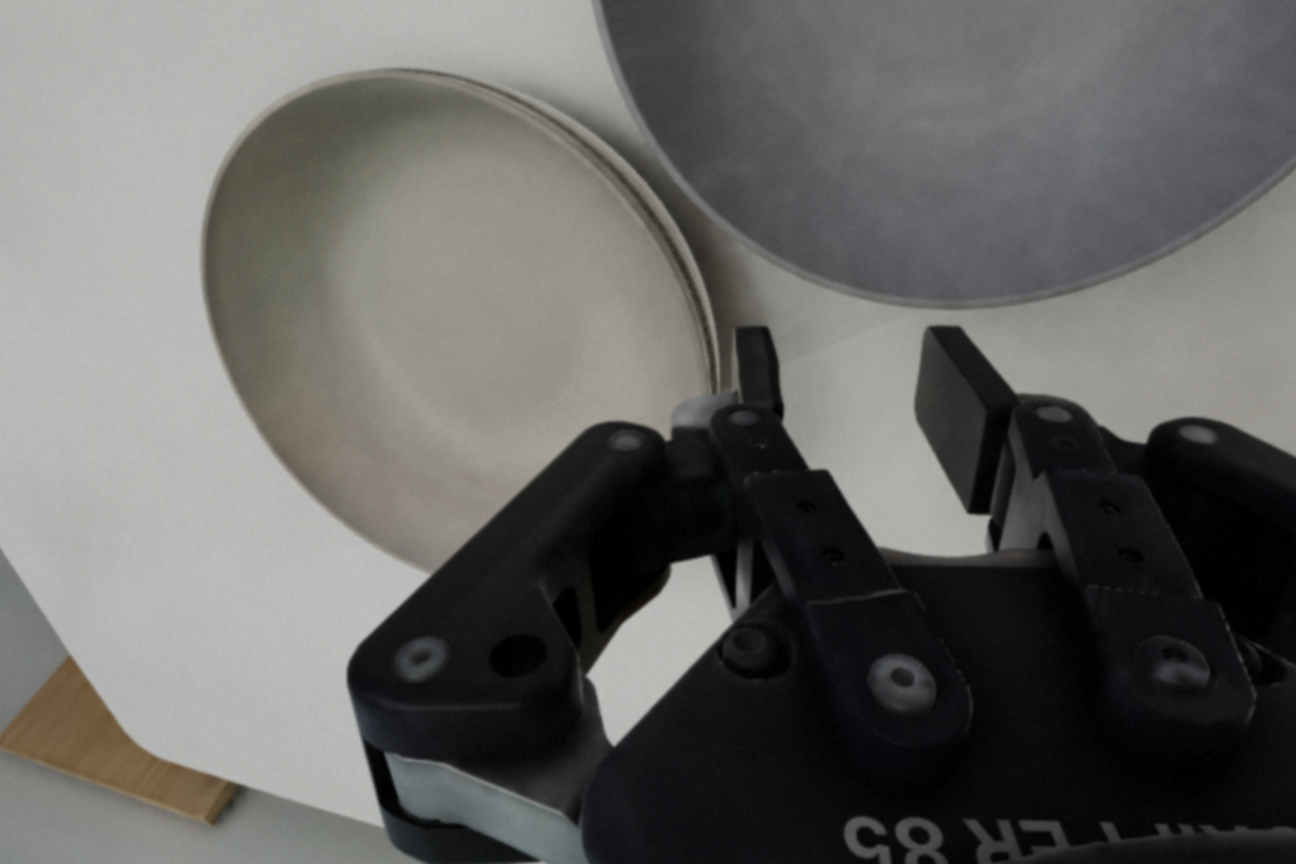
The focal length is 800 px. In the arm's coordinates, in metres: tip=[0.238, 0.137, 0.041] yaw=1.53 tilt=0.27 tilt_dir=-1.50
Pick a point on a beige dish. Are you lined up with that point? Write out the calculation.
Beige dish: at (650, 207)
Where the gripper would land: (883, 202)
Error right in the image ≈ -0.071 m
Error up in the image ≈ 0.008 m
Image right, in the arm's axes = (cos(yaw), sin(yaw)) = (cos(1.53), sin(1.53)) = (0.041, 0.999)
Image up, in the arm's axes = (-sin(yaw), cos(yaw)) = (-0.999, 0.041)
Move = error right × image right + error up × image up = -0.071 × (0.041, 0.999) + 0.008 × (-0.999, 0.041) = (-0.011, -0.071) m
Target = tip + move = (0.238, 0.137) + (-0.011, -0.071) = (0.227, 0.066) m
Distance to move = √((-0.011)² + (-0.071)²) = 0.072 m
Lined up (within 0.02 m)? 0.072 ≥ 0.02, so no
